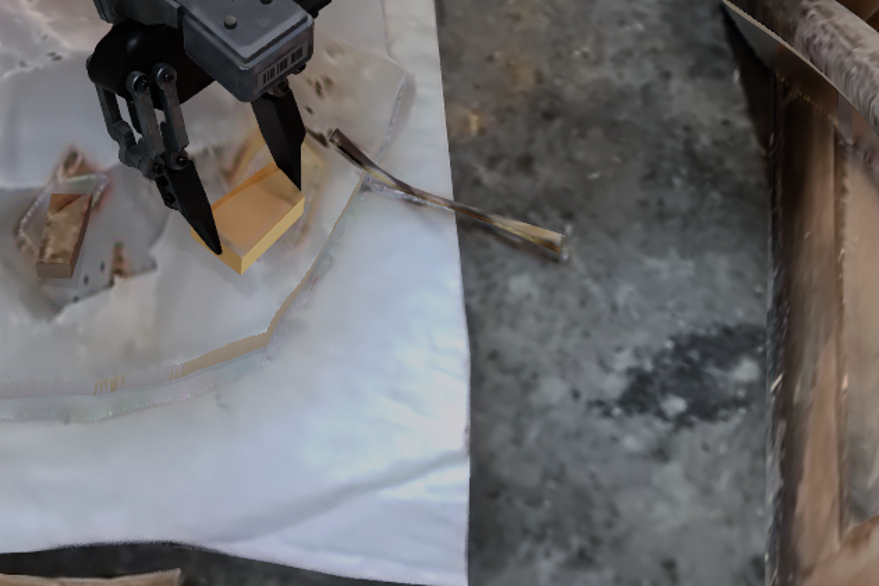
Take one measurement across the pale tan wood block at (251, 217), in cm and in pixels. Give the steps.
True size ≈ 3.2 cm
Edge pixels: (227, 193), (274, 240)
Apparent size = √((274 − 227)² + (240 − 193)²) = 66 px
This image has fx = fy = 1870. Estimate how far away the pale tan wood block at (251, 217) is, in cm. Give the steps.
Depth = focal length × true size ÷ apparent size = 1870 × 3.2 ÷ 66 = 90.7 cm
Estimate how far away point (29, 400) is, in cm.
91.2
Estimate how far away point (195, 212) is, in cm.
86.0
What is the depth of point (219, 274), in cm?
92.1
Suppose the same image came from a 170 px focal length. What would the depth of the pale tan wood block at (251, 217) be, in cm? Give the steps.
Depth = focal length × true size ÷ apparent size = 170 × 3.2 ÷ 66 = 8.2 cm
